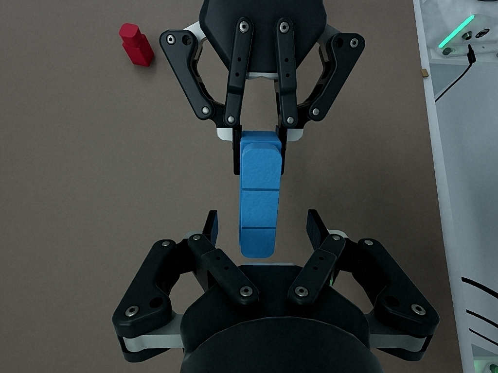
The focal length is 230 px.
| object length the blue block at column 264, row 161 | 10 centimeters. |
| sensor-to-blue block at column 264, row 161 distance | 15 centimeters. |
